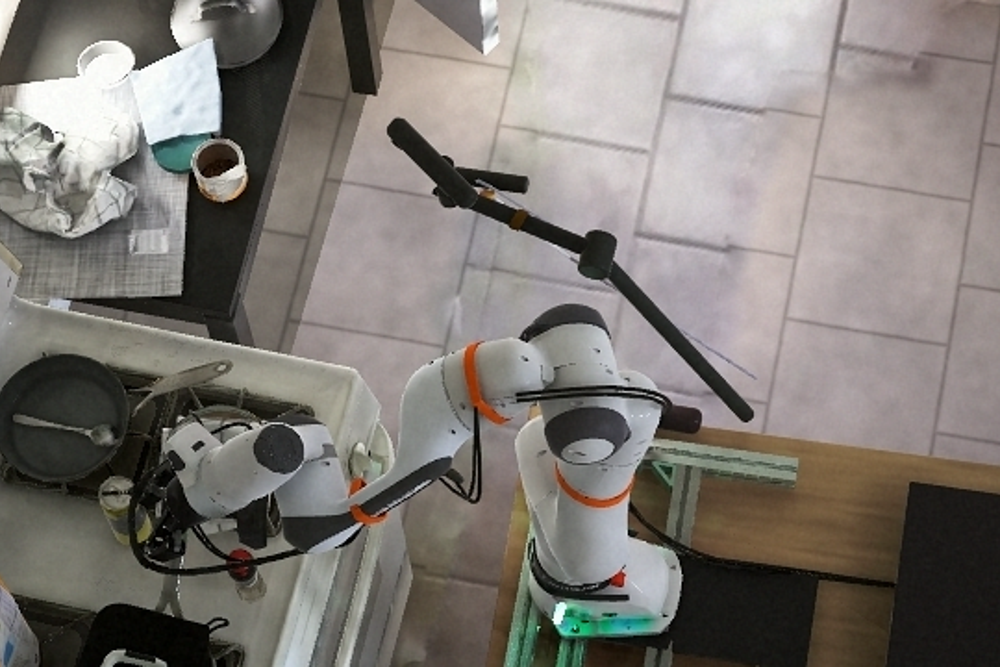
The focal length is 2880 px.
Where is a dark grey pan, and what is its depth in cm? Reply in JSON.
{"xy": [47, 451], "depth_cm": 430.4}
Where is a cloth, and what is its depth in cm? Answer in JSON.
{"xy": [163, 97], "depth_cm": 476.4}
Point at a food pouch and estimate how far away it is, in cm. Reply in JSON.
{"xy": [23, 651], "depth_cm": 411.1}
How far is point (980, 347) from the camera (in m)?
5.318
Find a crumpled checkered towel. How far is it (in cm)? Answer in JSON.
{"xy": [69, 180], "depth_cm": 467.0}
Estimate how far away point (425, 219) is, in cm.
550.1
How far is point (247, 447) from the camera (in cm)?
374.6
